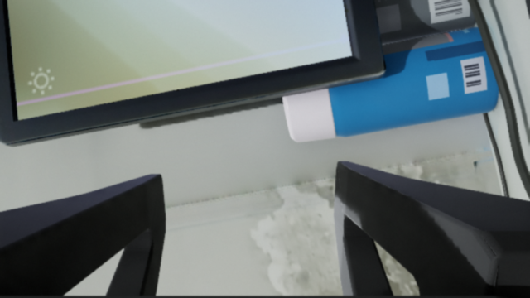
> The black cord near (510, 122): left or right of the hand? Answer in JSON.
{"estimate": "right"}
> How much left-right adjustment before the fingers are lined up with the spot at (26, 69)? [meters] Roughly is fine. Answer in JSON. Positive means right.
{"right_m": -0.20}
> Which way should I jog the tool to line it up with the spot at (292, 57), left or right? Answer in JSON.
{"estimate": "right"}
> how far the spot at (419, 93) from gripper fingers
[meters] Roughly is fine. Answer in JSON.
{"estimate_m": 0.33}
